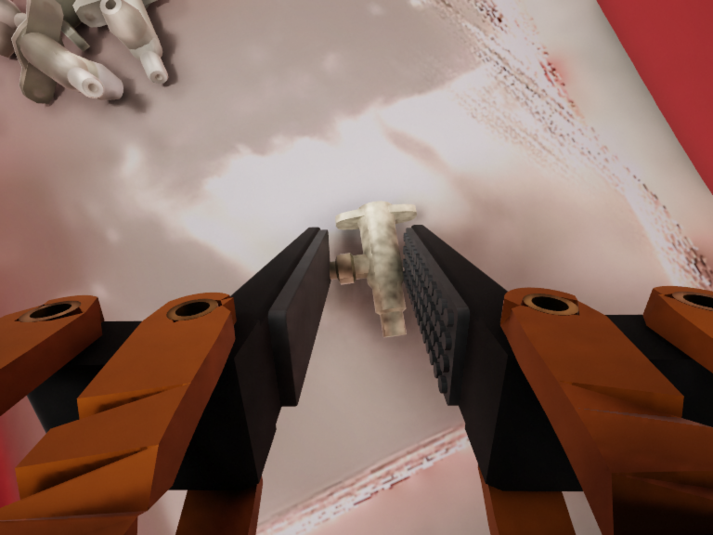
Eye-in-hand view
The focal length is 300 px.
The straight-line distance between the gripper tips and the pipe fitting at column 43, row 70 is seventeen centimetres.
